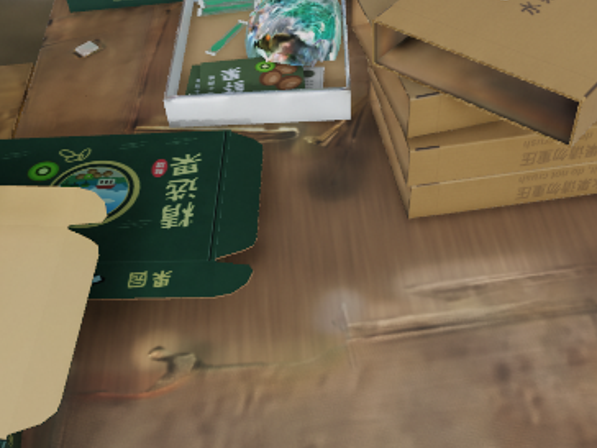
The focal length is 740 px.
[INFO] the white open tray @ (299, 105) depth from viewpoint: 137 cm.
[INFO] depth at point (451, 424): 97 cm.
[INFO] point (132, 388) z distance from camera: 102 cm.
